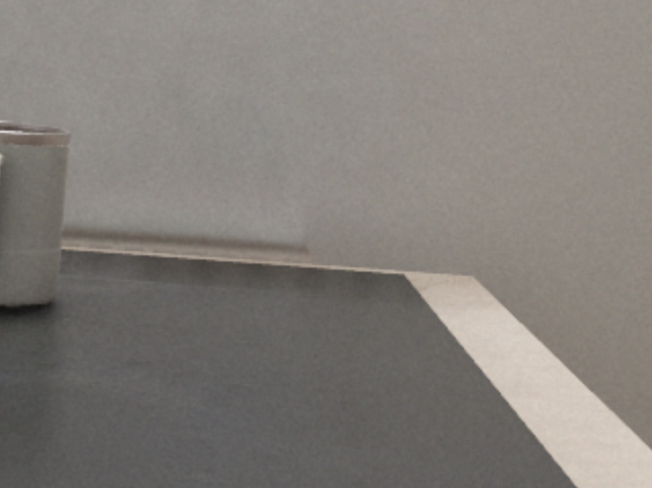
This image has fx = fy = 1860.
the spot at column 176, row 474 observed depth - 74.9 cm
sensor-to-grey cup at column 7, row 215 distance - 102.9 cm
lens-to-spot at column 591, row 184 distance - 131.4 cm
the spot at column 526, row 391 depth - 96.5 cm
